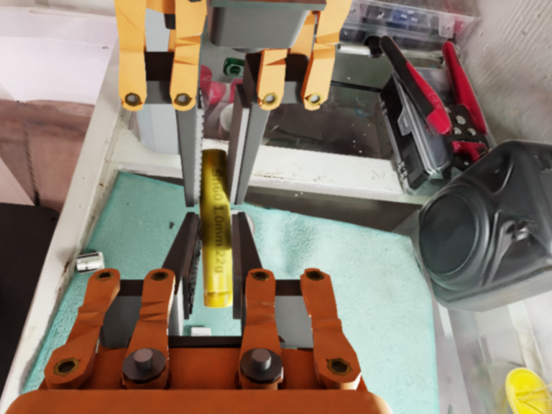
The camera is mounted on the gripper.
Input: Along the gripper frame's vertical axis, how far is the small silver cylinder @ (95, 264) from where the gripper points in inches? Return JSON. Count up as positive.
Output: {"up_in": -3.0}
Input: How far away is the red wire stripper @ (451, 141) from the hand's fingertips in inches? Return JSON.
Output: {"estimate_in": 11.0}
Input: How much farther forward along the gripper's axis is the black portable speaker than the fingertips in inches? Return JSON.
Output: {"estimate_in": 2.9}
